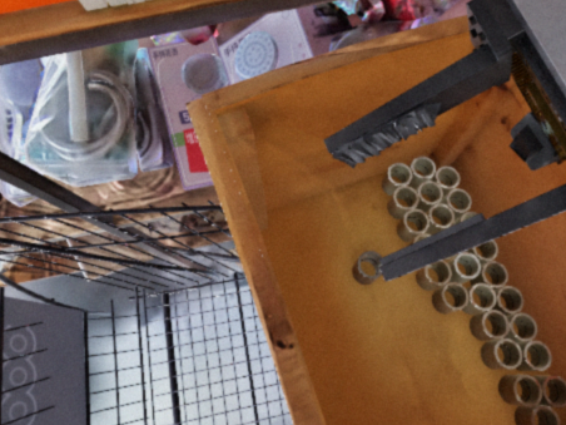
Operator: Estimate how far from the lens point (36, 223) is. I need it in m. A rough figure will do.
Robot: ~0.81 m.
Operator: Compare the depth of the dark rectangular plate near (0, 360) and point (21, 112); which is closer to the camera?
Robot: The dark rectangular plate near (0, 360).
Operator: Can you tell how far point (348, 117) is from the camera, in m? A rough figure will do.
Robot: ~0.42 m.
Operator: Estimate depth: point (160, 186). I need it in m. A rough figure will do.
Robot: ~0.80 m.
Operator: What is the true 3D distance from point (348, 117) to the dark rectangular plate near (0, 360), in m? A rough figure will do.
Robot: ~0.40 m.
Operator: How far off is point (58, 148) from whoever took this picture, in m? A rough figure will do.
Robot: ~0.72 m.
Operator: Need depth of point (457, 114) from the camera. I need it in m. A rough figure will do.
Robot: ~0.49 m.
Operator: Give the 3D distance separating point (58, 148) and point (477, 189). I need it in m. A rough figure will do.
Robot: ~0.62 m.
